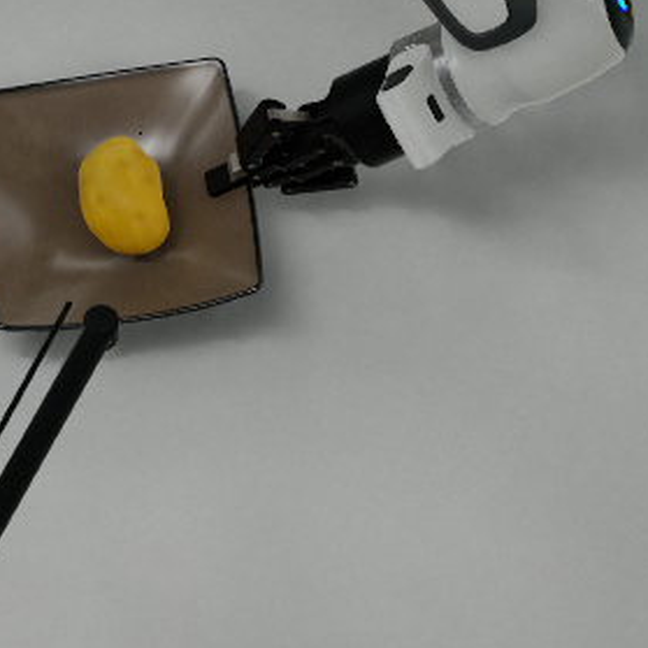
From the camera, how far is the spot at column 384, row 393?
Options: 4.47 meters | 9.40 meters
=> 4.47 meters
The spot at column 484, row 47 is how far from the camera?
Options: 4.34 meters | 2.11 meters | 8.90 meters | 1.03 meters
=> 4.34 meters
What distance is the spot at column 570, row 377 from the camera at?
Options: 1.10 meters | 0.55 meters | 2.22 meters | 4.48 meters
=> 4.48 meters
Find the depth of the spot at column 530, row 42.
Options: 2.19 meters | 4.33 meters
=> 4.33 meters
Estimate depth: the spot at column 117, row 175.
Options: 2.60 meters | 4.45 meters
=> 4.45 meters
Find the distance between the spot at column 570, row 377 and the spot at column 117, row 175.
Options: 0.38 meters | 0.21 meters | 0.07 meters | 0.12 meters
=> 0.38 meters
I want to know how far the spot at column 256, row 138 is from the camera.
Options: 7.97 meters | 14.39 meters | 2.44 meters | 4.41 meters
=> 4.41 meters
